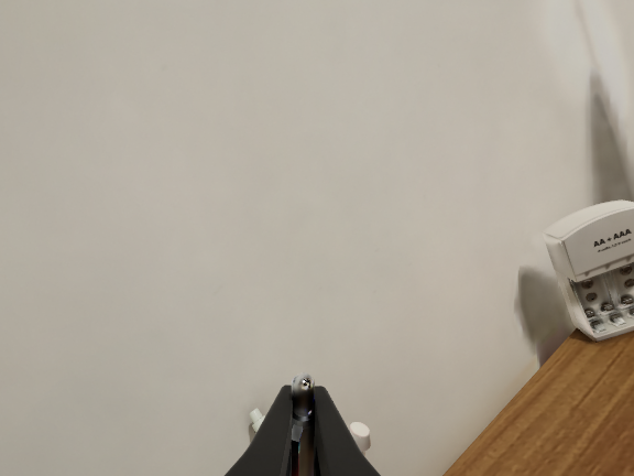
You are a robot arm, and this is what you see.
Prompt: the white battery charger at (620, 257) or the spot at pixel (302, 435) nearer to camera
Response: The spot at pixel (302, 435)

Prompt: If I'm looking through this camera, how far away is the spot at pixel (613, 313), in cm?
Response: 31.3 centimeters

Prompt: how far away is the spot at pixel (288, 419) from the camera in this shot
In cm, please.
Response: 7.9 centimeters

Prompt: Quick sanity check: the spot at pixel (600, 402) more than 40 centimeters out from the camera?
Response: No

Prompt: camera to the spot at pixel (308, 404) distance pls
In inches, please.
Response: 3.5 inches

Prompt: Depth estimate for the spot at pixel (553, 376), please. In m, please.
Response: 0.295 meters

